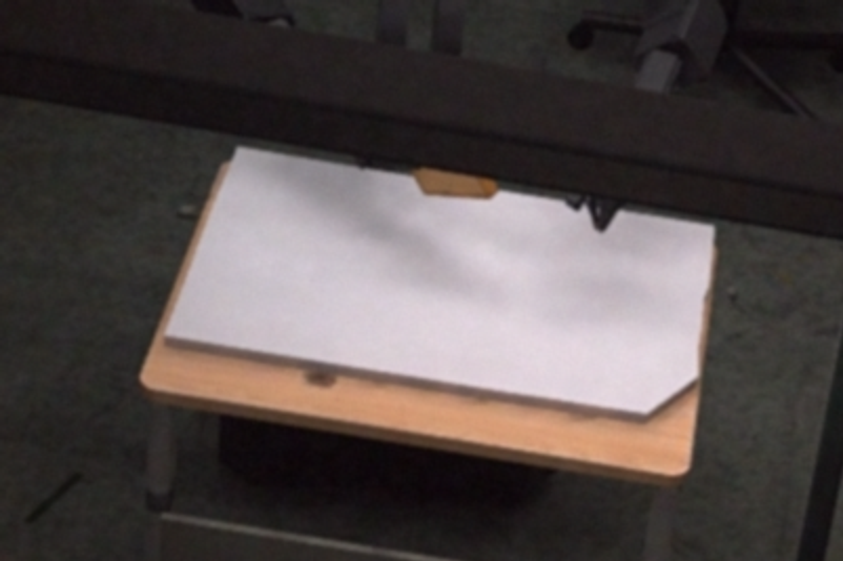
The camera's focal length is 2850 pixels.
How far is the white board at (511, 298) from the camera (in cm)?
434.7
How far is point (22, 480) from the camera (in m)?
4.971
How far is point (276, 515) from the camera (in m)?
4.993
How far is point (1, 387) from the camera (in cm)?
515.4
